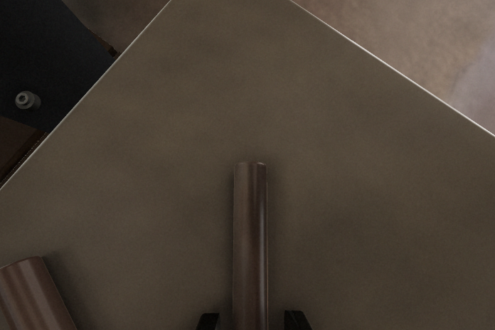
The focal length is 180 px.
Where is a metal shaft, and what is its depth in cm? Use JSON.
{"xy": [254, 303], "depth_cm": 5.6}
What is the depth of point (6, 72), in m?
0.176
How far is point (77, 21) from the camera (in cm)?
19.5
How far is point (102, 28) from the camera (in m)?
0.860
